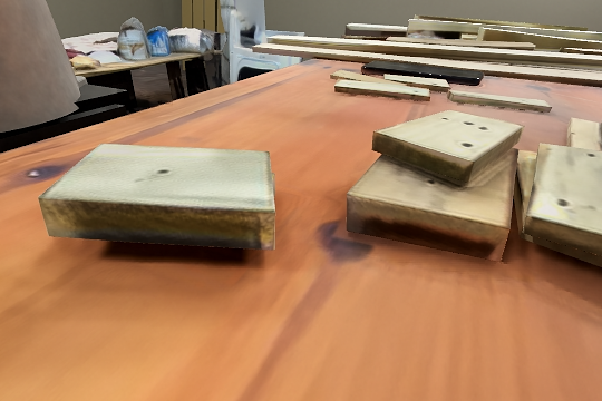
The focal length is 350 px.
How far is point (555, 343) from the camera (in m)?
0.10
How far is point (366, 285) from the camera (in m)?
0.11
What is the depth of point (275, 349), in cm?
9.0
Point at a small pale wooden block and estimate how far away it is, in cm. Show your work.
Pixel: (130, 176)
Edge pixels: (48, 188), (274, 200)
Size in pixels = √((274 - 48)² + (200 - 188)²) = 226 px
Actual size ≈ 6.9 cm
Depth = focal length × actual size / size in pixels = 350 × 6.9 / 226 = 10.7 cm
